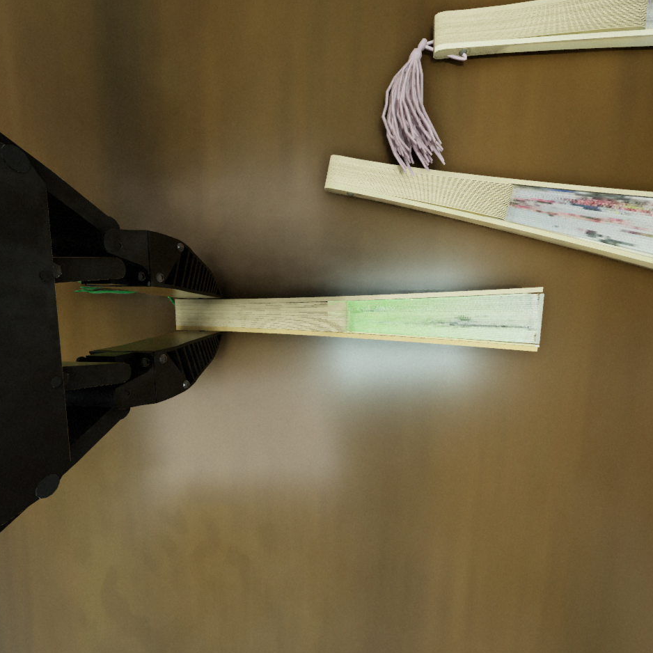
Of the point at <26, 518> and the point at <178, 88>, the more remote from the camera is the point at <26, 518>.
The distance between the camera and the green folding fan at <384, 321> comes out to 6 in.
From the lens, the point at <247, 468> is about 8 in away.
